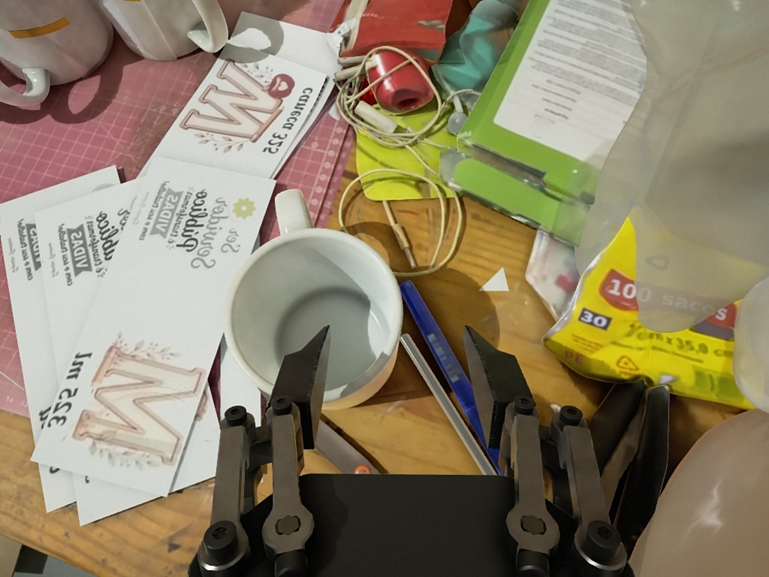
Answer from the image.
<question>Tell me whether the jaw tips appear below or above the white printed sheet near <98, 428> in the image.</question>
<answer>above</answer>
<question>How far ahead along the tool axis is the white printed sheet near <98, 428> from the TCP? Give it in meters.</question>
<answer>0.041</answer>
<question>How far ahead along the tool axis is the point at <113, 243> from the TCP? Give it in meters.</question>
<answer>0.122</answer>
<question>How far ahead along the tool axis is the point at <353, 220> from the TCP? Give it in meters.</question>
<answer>0.144</answer>
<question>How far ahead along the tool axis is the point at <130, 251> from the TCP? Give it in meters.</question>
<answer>0.116</answer>
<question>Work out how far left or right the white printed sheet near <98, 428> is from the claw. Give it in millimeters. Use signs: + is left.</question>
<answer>180</answer>
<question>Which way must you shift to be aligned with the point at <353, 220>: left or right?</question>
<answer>left</answer>
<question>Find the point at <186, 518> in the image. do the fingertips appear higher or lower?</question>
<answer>higher</answer>
